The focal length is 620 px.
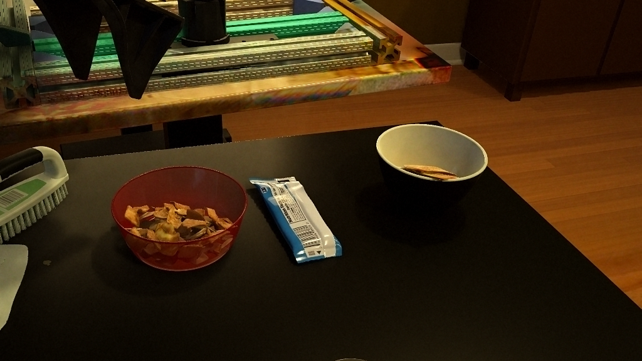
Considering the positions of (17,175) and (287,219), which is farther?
(17,175)

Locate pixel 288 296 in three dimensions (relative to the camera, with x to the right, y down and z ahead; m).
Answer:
(-0.029, 0.100, 0.538)

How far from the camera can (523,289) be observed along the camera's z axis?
567 millimetres

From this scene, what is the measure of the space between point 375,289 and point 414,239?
0.089m

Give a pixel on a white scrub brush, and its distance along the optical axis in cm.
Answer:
[12, 216], 56.4 cm

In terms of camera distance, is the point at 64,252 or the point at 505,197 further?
the point at 505,197

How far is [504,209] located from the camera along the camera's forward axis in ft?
2.210

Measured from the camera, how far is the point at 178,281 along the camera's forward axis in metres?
0.543

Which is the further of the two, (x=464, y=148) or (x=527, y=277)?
(x=464, y=148)

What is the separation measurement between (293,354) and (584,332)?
0.819 feet

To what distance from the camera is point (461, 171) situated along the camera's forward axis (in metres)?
0.672

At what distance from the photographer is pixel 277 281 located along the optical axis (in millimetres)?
553

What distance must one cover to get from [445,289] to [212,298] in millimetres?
207

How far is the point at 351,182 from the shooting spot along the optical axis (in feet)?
2.286

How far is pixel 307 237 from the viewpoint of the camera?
58.5cm

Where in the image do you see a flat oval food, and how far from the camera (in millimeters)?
(430, 170), 600 millimeters

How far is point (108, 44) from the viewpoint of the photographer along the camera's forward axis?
0.782 metres

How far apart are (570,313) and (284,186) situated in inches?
11.79

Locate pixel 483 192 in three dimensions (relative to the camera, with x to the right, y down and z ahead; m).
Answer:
(0.184, 0.014, 0.699)
